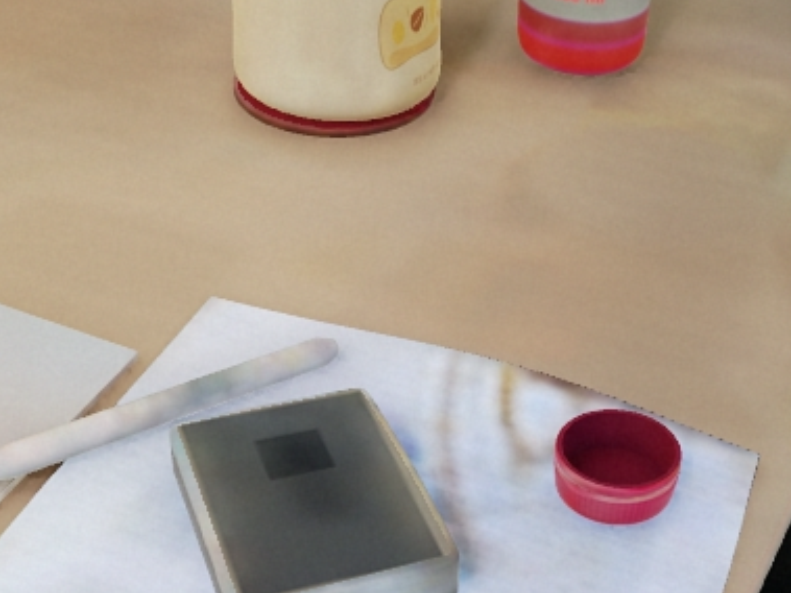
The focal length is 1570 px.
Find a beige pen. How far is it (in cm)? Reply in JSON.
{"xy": [53, 449], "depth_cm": 51.2}
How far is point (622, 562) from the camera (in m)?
0.500
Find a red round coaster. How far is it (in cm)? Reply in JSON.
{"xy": [272, 113], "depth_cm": 70.9}
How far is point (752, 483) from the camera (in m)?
0.534
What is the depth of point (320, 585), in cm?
45.8
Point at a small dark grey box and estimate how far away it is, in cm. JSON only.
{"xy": [280, 537], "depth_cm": 47.2}
